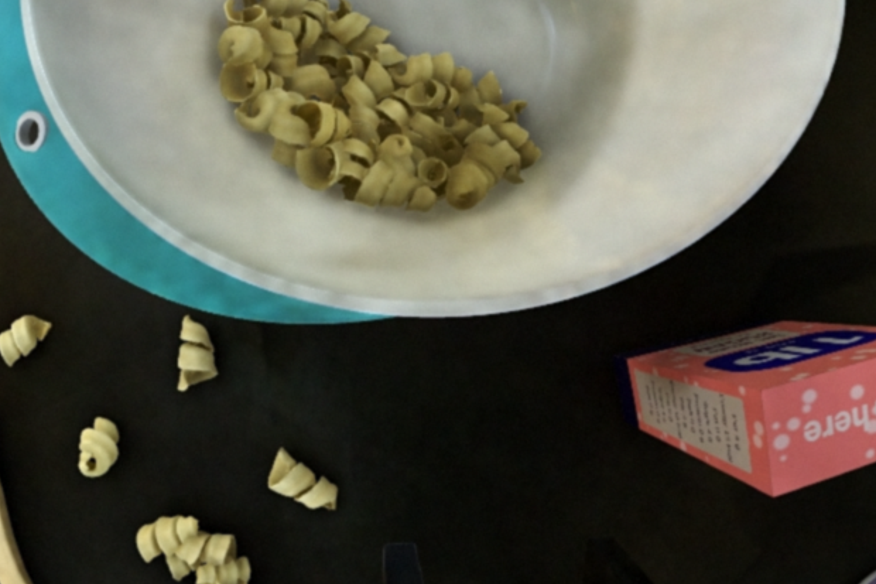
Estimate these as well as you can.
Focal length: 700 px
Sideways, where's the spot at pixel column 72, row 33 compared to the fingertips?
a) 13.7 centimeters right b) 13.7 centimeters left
b) 13.7 centimeters left

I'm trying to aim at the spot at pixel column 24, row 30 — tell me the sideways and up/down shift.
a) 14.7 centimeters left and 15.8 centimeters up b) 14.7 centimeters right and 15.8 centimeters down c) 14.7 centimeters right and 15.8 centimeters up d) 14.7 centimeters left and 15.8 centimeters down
a) 14.7 centimeters left and 15.8 centimeters up

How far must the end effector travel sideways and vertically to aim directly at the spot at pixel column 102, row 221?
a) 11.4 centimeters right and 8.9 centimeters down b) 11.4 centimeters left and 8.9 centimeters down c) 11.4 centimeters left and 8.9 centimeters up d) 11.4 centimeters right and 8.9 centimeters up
c) 11.4 centimeters left and 8.9 centimeters up

